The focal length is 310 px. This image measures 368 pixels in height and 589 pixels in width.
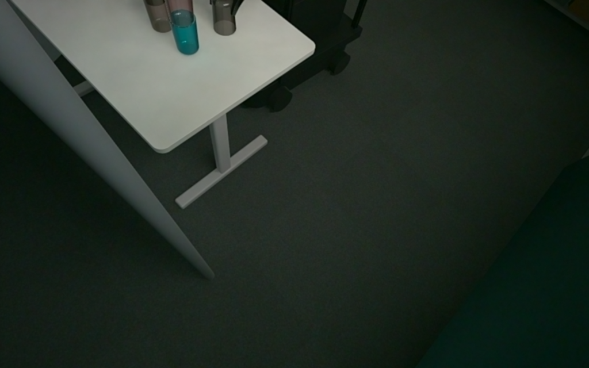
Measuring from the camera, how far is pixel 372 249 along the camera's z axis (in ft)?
5.01

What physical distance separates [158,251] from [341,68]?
4.855 feet

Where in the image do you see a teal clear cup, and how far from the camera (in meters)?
[183,37], 0.843 meters

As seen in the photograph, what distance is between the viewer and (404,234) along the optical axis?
5.199 ft

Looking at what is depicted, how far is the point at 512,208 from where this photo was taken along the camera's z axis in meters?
1.74

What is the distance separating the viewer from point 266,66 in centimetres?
93.5

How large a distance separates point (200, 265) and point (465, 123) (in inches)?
70.54

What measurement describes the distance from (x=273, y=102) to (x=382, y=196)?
780mm

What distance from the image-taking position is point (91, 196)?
4.745 feet

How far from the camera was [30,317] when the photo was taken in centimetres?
121.8

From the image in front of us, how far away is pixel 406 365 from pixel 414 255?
490 millimetres

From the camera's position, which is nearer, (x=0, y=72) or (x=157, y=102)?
(x=0, y=72)

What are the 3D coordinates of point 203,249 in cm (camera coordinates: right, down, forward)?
(-41.5, 29.9, 141.6)

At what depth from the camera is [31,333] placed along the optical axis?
1.20 m

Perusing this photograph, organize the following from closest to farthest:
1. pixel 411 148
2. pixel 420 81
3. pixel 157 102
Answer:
pixel 157 102 → pixel 411 148 → pixel 420 81

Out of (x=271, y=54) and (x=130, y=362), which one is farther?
(x=130, y=362)

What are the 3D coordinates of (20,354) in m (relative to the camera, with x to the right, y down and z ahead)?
(-1.024, 0.638, 1.165)

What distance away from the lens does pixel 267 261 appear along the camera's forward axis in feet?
4.70

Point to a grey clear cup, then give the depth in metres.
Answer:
(222,7), 0.882 metres
